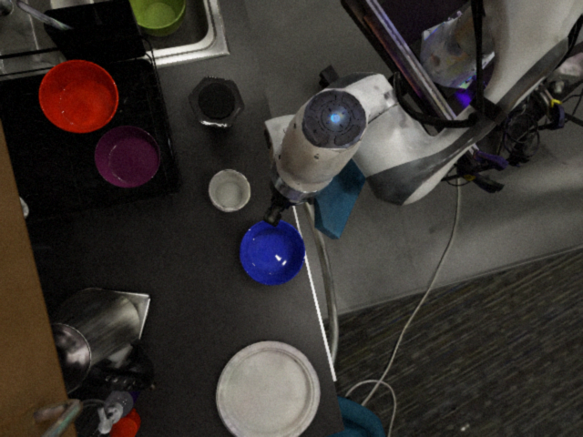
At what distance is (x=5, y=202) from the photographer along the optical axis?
316mm

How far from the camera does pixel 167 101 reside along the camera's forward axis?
0.854m

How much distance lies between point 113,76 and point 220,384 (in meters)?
0.687

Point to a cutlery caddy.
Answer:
[98, 26]

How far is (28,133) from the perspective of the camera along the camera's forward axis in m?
0.789

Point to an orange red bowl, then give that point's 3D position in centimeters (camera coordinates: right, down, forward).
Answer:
(93, 92), at (-39.6, -25.2, 78.1)

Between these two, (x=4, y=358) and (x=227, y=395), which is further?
(x=227, y=395)

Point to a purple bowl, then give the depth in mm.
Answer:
(122, 154), 785 mm

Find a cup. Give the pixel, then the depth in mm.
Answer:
[223,194], 834 mm

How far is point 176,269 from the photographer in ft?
2.764

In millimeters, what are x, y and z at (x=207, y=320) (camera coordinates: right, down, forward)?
(-183, 223, 848)

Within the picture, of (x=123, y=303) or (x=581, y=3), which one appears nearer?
(x=581, y=3)

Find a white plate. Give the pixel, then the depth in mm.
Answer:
[264,386], 858 mm

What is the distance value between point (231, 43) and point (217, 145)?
9.24 inches

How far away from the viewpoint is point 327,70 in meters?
1.726

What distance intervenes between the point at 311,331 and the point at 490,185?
0.661 meters

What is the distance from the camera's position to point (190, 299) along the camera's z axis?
2.770 feet

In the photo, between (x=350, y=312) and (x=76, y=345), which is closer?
(x=76, y=345)

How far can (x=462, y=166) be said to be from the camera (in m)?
1.091

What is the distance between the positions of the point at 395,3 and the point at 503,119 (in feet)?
2.432

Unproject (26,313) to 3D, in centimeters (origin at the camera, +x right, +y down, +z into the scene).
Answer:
(-20.8, 7.5, 30.7)

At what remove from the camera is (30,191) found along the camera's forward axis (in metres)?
0.785
